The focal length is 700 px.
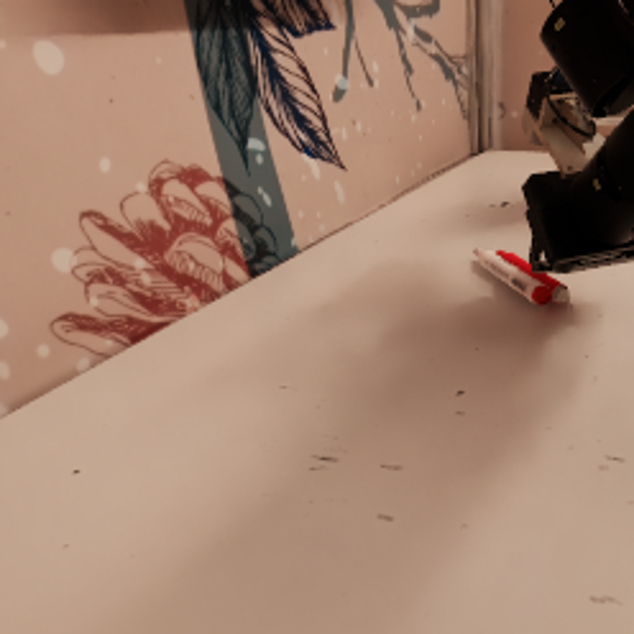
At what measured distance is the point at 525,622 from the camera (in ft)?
0.845

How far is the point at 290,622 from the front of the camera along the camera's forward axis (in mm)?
280

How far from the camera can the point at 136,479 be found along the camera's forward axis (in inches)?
15.28

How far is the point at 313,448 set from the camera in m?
0.391

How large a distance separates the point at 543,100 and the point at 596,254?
118 millimetres

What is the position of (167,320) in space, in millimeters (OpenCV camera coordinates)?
(-123, 4, 636)

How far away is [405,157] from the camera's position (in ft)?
3.336

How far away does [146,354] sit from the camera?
53.5cm

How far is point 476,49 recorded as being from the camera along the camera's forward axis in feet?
3.751

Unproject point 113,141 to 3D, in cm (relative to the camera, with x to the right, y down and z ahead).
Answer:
(-15.3, -13.6, 58.9)

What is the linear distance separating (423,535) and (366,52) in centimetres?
73.6

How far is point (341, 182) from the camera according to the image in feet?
2.853

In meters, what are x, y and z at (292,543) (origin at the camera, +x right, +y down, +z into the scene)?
(-0.009, 0.102, 0.322)

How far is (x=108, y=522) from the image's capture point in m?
0.357
